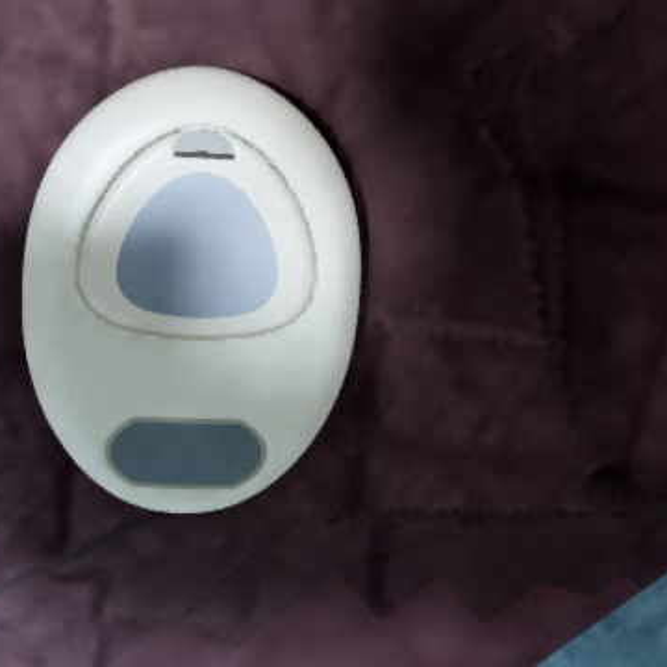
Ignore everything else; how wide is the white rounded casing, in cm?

3.3 cm

